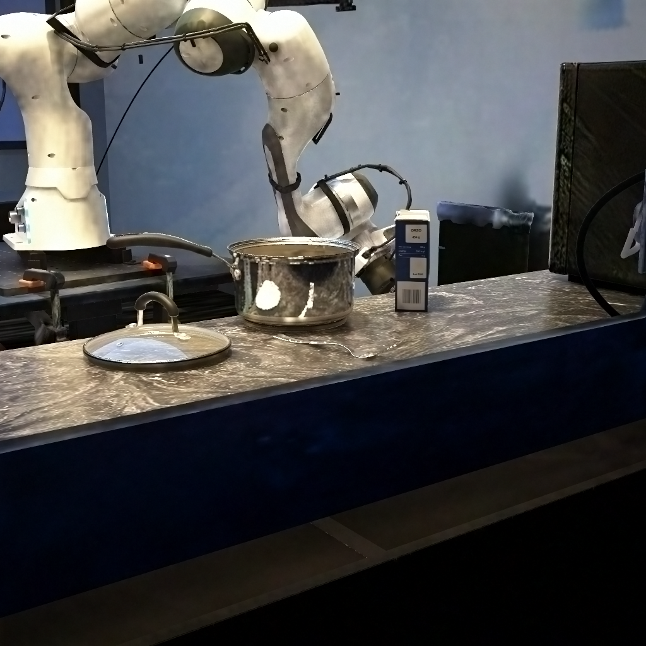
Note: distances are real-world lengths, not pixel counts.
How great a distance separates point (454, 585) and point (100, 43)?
1098mm

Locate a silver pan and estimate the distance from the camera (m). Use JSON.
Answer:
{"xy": [290, 298], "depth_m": 1.166}

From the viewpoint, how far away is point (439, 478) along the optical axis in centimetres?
71.5

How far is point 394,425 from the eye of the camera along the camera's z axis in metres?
0.678

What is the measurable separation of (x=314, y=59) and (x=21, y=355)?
668 mm

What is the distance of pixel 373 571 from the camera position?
66.7 centimetres

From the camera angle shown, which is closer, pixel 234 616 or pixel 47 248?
pixel 234 616

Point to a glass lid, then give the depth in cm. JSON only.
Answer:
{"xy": [121, 346], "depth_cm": 103.4}

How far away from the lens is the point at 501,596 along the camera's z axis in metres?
0.758

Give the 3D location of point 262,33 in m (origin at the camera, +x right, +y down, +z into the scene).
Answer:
(-0.091, -0.439, 1.419)

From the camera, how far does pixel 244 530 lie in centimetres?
61.6

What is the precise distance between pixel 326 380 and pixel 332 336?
547 millimetres

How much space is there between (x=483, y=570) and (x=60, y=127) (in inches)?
44.38

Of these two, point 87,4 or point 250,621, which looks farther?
point 87,4

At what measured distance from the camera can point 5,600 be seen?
527 millimetres

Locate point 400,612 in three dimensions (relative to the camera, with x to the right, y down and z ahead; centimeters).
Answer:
(5.8, 21.4, 69.2)

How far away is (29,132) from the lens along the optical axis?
1.575 m

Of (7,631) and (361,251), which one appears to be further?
(361,251)

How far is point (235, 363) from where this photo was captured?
1.046 metres

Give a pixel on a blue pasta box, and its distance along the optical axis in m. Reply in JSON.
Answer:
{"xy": [416, 259], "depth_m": 1.281}
